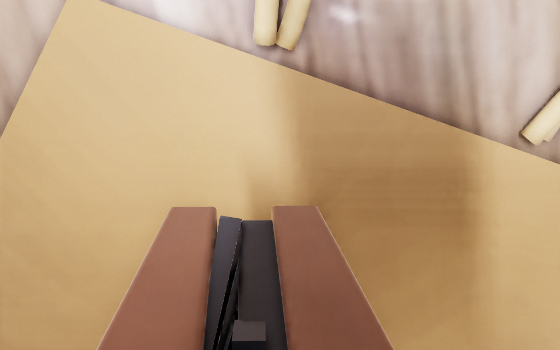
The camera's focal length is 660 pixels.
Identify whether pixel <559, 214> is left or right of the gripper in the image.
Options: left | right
right
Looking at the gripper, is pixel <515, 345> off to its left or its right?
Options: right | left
right
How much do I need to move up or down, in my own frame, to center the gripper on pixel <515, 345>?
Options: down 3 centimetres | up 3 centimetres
down 3 centimetres
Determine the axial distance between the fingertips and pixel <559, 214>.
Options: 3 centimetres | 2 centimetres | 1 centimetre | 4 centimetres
4 centimetres
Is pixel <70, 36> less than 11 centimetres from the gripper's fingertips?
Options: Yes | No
Yes
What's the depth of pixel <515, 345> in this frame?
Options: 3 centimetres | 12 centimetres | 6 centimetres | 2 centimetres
12 centimetres
